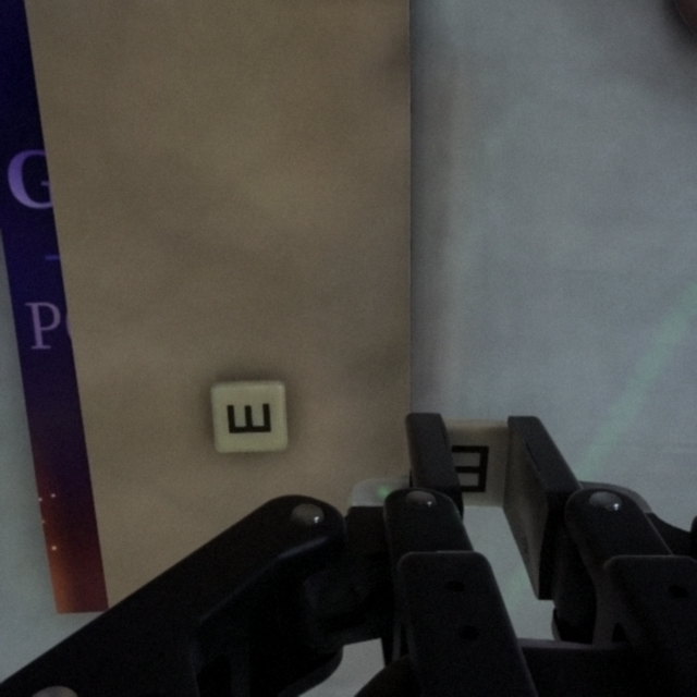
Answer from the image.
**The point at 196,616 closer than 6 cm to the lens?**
No.

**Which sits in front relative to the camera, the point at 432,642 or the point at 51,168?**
The point at 432,642.

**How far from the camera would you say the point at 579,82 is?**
21.5 cm.

